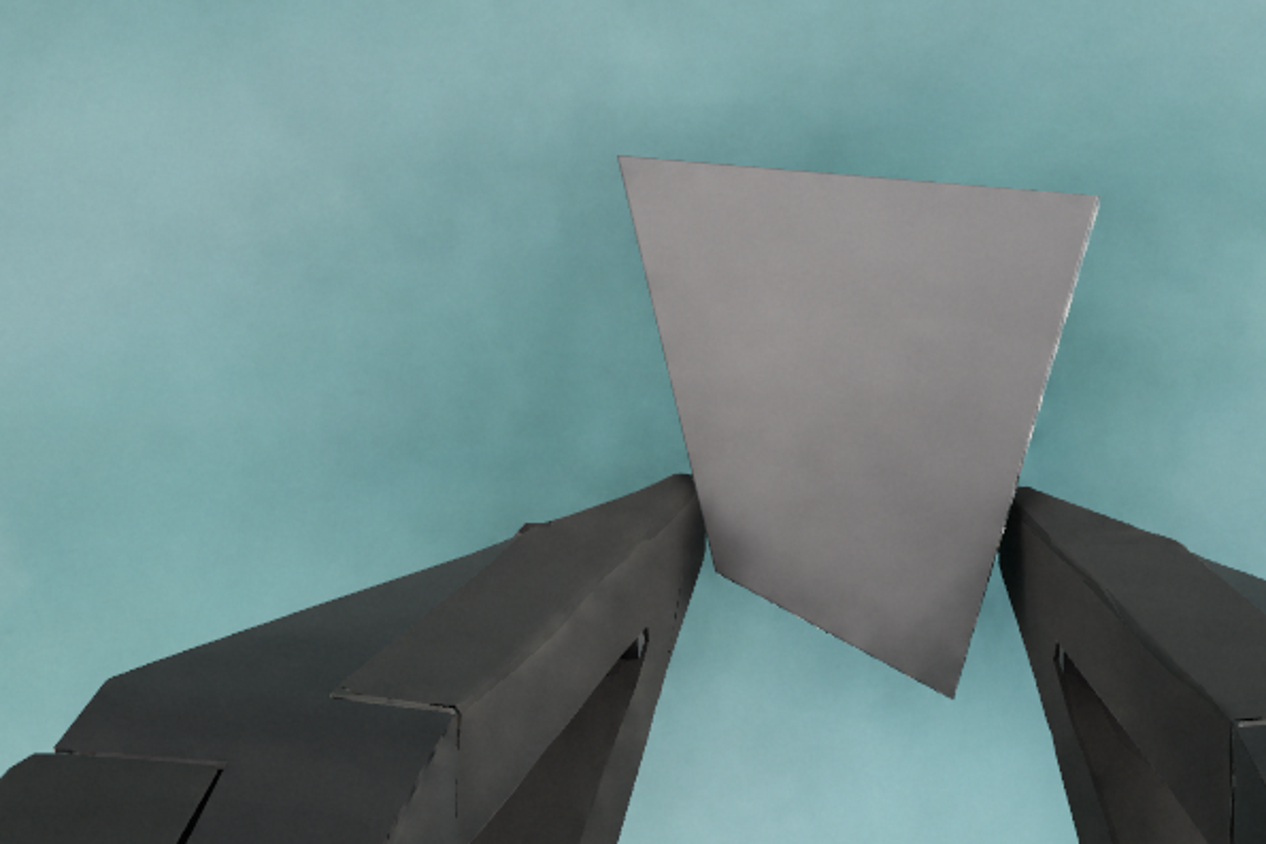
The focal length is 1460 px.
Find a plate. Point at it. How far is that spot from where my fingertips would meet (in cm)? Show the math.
Where the fingertips would meet: at (851, 512), depth ~ 16.5 cm
Plate: at (860, 475), depth ~ 16.0 cm
Forward = object depth - fingertip depth = 16.0 - 16.5 = -0.5 cm
Right of the fingertips ~ 0.1 cm
Down from the fingertips ~ -0.5 cm
Distance = sqrt(forward**2 + right**2 + down**2) = sqrt((-0.5)**2 + 0.1**2 + (-0.5)**2) = 0.7 cm
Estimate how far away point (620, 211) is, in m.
0.223
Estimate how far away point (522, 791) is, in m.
0.136
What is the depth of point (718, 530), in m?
0.161
